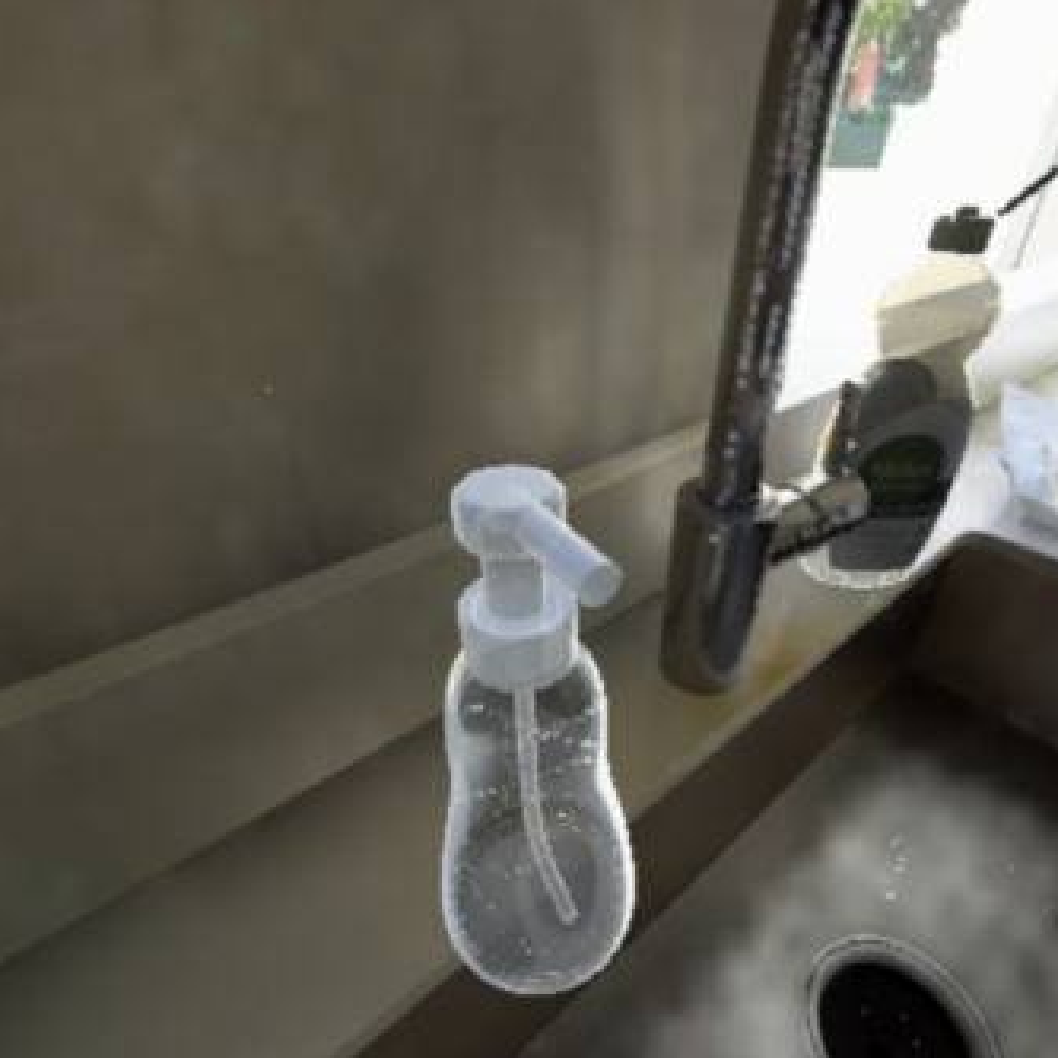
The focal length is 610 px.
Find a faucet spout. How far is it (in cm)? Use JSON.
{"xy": [795, 52], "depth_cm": 19.0}
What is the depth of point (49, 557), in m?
0.196
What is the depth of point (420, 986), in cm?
22.5
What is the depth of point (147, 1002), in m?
0.218
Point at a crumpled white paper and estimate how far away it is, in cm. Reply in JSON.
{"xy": [1030, 424], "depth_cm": 56.3}
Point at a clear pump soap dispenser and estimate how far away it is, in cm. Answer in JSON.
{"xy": [532, 792], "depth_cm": 16.5}
